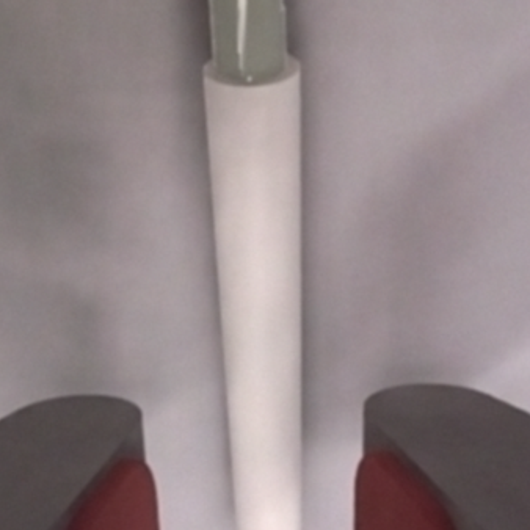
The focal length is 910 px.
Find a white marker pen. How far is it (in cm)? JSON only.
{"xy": [262, 207], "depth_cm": 12.3}
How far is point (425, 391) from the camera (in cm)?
13.1
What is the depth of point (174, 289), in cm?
14.7
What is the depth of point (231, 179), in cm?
12.2
